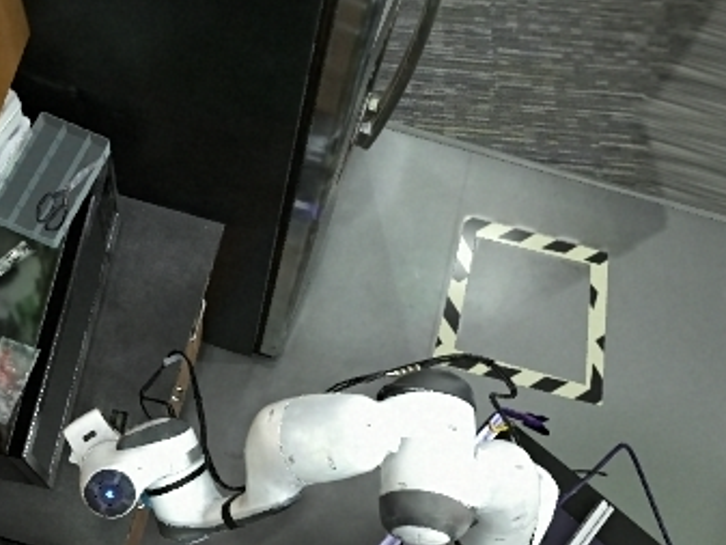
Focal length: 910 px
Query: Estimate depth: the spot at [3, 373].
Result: 1.3 m.
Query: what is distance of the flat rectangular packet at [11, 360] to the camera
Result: 1.3 m.
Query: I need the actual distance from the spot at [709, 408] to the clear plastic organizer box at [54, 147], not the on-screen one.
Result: 2.1 m.
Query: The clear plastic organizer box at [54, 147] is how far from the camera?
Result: 1.5 m.
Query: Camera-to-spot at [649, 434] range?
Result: 2.7 m.
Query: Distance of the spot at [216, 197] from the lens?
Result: 1.7 m.
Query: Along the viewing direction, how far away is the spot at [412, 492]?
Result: 1.0 m.
